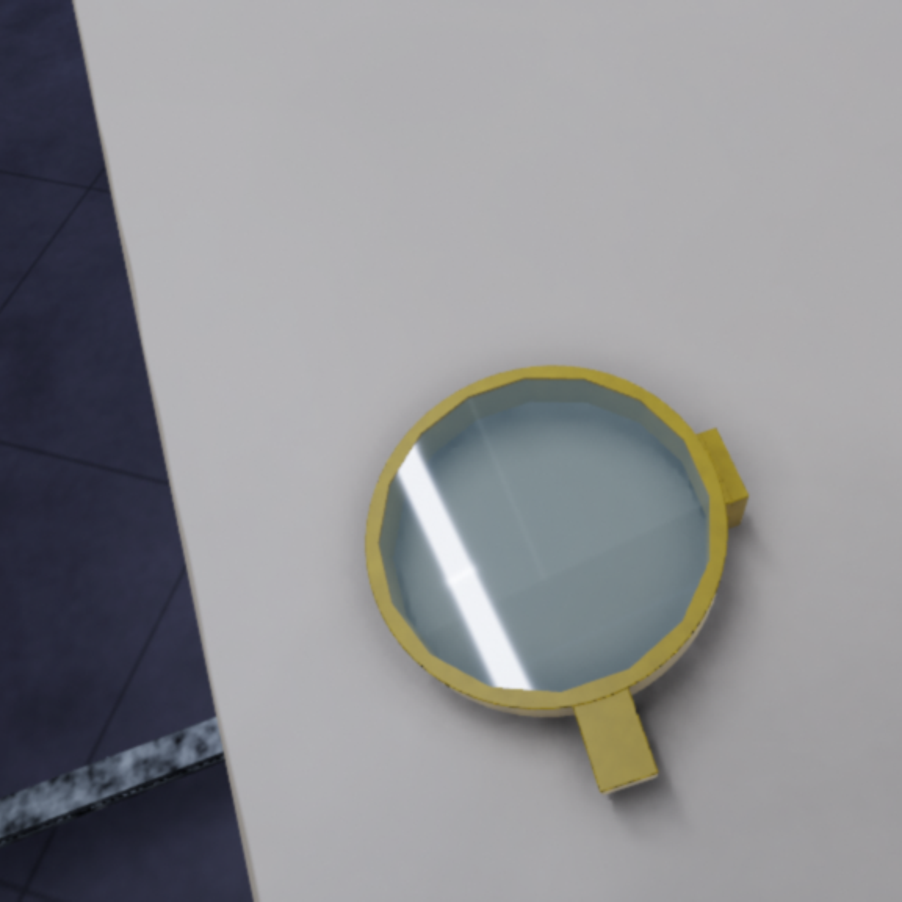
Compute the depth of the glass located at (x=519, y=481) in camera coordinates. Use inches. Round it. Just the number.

8

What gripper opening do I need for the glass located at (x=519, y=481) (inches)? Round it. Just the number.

4

